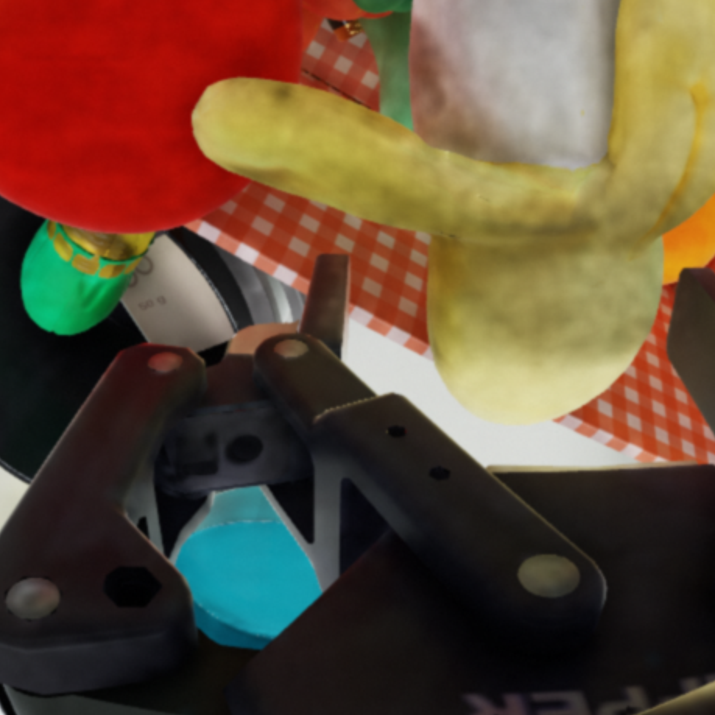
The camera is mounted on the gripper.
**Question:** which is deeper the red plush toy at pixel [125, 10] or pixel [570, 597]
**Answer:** The red plush toy at pixel [125, 10]

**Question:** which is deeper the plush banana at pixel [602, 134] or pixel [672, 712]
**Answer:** The plush banana at pixel [602, 134]

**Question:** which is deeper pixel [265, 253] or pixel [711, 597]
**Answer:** Pixel [265, 253]

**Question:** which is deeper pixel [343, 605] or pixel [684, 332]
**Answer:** Pixel [684, 332]

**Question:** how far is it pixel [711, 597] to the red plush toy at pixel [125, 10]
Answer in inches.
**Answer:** Around 4.7 in

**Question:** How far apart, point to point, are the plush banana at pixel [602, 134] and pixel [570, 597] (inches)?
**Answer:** Around 3.0 in

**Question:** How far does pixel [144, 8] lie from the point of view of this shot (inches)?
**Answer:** Around 4.6 in

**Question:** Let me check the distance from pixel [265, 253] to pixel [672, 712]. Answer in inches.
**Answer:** Around 6.3 in

